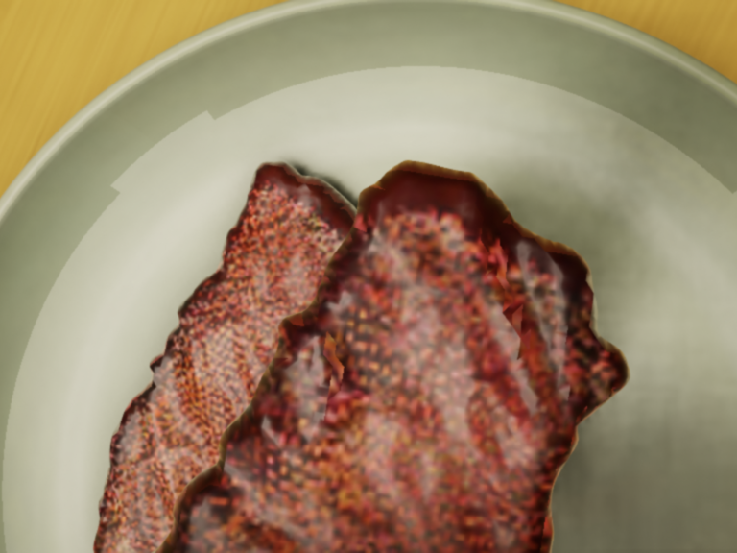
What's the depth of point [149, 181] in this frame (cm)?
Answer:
Approximately 18.6 cm
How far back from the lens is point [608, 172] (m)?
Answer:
Approximately 0.171 m
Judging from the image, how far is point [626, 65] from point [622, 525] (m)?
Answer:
Approximately 0.095 m
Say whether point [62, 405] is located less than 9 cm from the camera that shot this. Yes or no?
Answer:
No
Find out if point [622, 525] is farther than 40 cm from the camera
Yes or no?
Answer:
No
